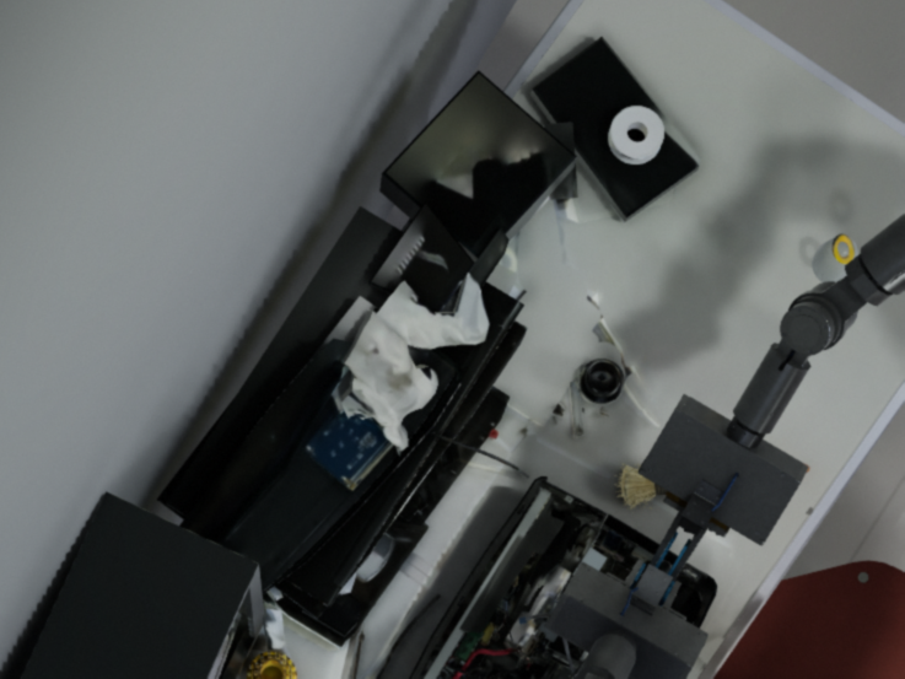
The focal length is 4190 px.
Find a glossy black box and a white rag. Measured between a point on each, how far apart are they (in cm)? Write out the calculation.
Glossy black box: pixel (483, 190), depth: about 441.6 cm
White rag: pixel (387, 389), depth: about 431.7 cm
Difference across the image: about 23.0 cm
Depth difference = 441.6 - 431.7 = 9.9 cm
Distance = sqrt(difference across the image^2 + depth difference^2) = sqrt(23.0^2 + 9.9^2) = 25.0 cm
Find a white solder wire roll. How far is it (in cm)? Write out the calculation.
Position in the image: (644, 120)
Opposite edges: (626, 163), (645, 106)
Span in the image = sqrt((645 - 626)^2 + (163 - 106)^2) = 60 px
Physical span: about 6.4 cm
Distance = focal length * physical span / span in the image = 4190 * 6.4 / 60 = 446.9 cm
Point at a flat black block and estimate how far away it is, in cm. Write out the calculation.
Position in the image: (593, 79)
Opposite edges: (567, 61), (665, 194)
Span in the image = sqrt((665 - 567)^2 + (194 - 61)^2) = 165 px
Physical span: about 17.8 cm
Distance = focal length * physical span / span in the image = 4190 * 17.8 / 165 = 452.0 cm
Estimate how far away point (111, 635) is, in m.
4.019
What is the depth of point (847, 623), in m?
4.815
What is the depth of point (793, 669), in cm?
480.3
